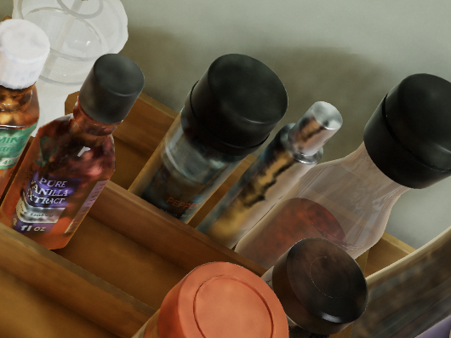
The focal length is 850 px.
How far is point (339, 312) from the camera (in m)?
0.410
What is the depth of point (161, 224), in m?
0.494
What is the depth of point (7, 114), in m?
0.406
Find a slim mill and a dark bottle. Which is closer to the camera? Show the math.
Slim mill: at (259, 199), depth ≈ 45.8 cm
Dark bottle: at (74, 150), depth ≈ 41.3 cm
Compare the depths: 41.3 < 45.8
Closer: dark bottle
